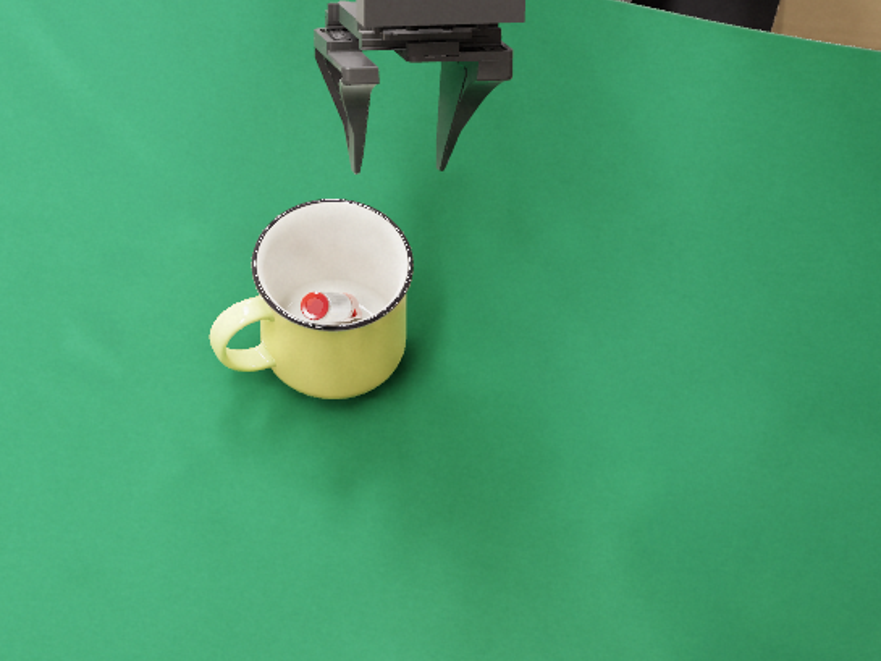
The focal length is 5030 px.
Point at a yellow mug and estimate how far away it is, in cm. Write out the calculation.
Position in the image: (369, 265)
Endpoints: (291, 387), (355, 202)
Apparent span = √((355 - 291)² + (387 - 202)²) = 196 px
Actual span ≈ 11.8 cm
Depth = focal length · actual span / apparent span = 5030 · 11.8 / 196 = 302.8 cm
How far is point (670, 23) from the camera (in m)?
3.175
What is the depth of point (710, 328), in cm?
303.6
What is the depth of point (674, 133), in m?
3.124
